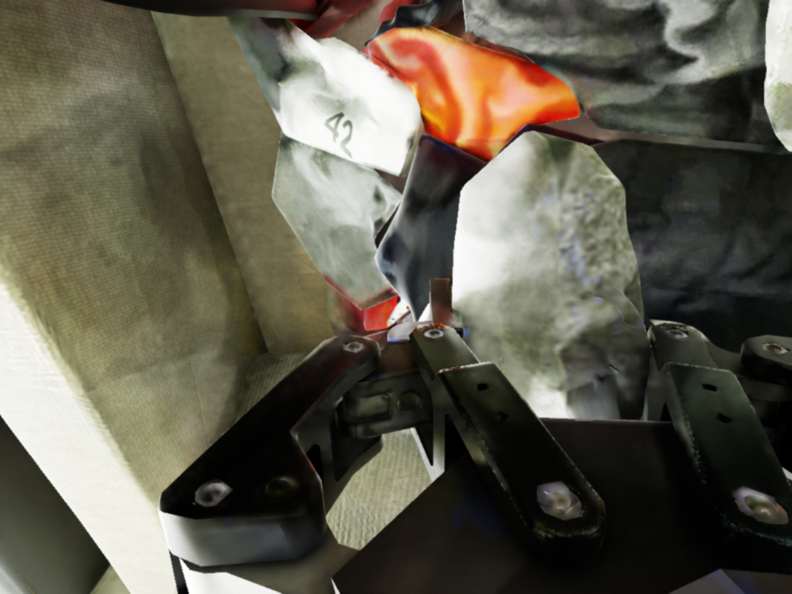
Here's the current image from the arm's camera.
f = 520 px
What forward advance puts the fingertips level with the orange cloth seen at <453, 108> (m)?

0.225

What lateral offset do the fingertips have to make up to be aligned with the orange cloth seen at <453, 108> (m)? Positive means right.

-0.008

Based on the hand-eye camera, up or down to aim at the orange cloth seen at <453, 108>?

up

